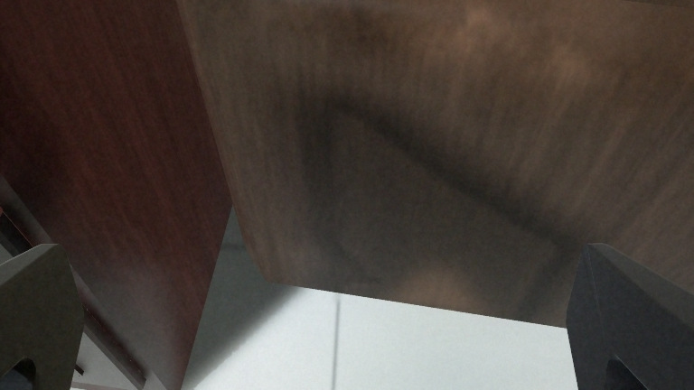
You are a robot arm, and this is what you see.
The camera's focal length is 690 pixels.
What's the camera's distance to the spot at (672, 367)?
6.6 centimetres

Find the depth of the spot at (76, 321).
9.4 centimetres

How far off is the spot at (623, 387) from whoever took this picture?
8.2 centimetres

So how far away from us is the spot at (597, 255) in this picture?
8.4 centimetres

